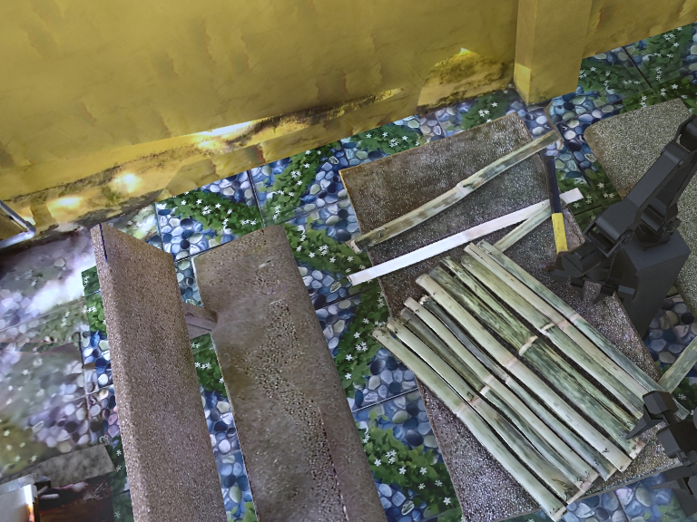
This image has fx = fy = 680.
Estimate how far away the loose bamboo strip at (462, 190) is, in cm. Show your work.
Actual size ≈ 63.9 cm
Endpoints: (353, 250), (559, 137)
Size in pixels = sqrt((559 - 353)^2 + (250 - 137)^2) = 235 px
Distance from the camera = focal length * actual size / size in pixels = 680 * 63.9 / 235 = 184.9 cm
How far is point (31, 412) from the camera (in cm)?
245.0
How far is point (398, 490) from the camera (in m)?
2.098
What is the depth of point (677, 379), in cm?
151.5
